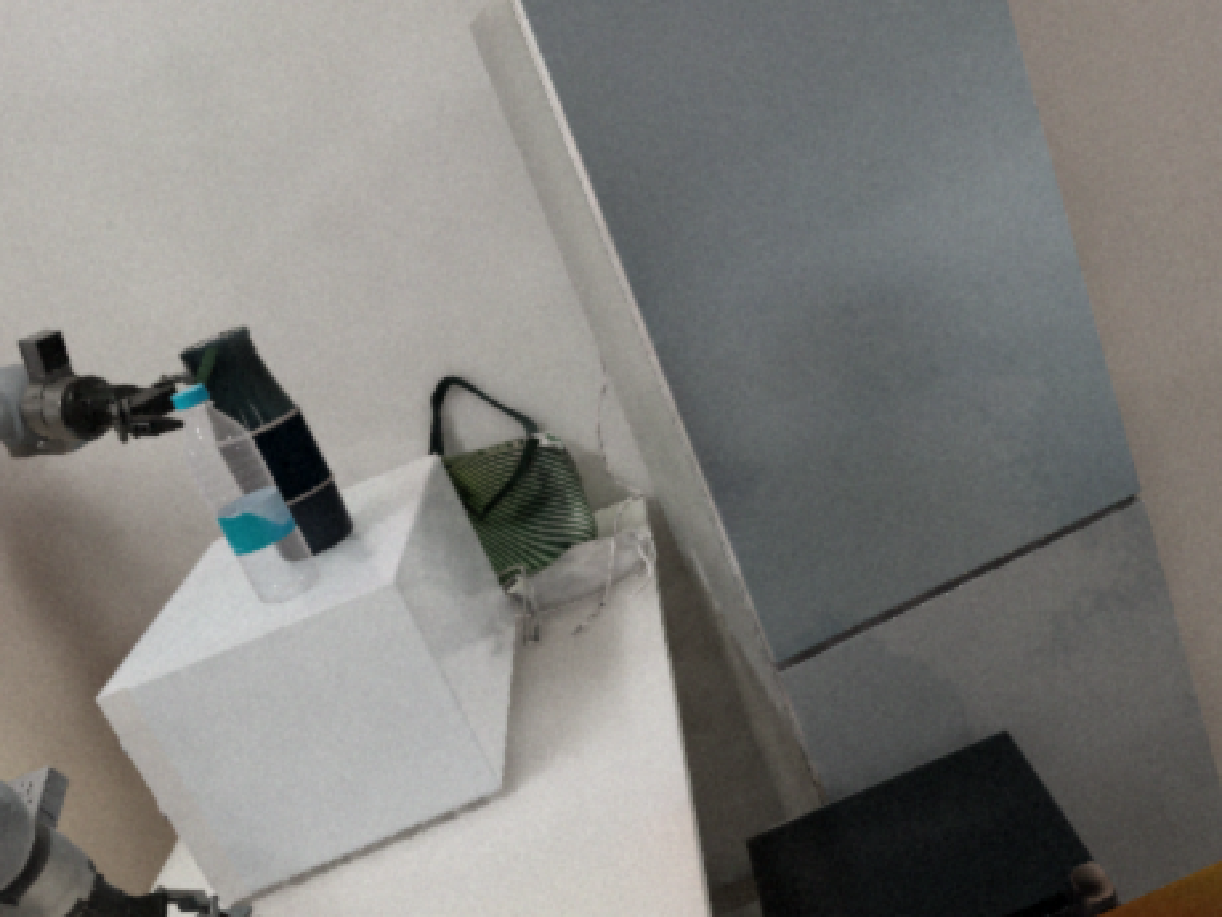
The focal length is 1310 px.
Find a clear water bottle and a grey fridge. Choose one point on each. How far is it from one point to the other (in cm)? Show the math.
Clear water bottle: at (264, 559), depth ≈ 129.9 cm
Grey fridge: at (838, 131), depth ≈ 138.9 cm
Offset in the image plane ≈ 72.5 cm
Depth offset = 138.9 - 129.9 = 9.0 cm
Distance = √(offset in the image plane² + depth offset²) = √(72.5² + 9.0²) = 73.1 cm
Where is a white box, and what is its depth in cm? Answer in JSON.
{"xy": [328, 676], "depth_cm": 128.1}
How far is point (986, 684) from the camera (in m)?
1.591
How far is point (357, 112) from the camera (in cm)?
189.8
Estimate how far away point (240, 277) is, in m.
1.933
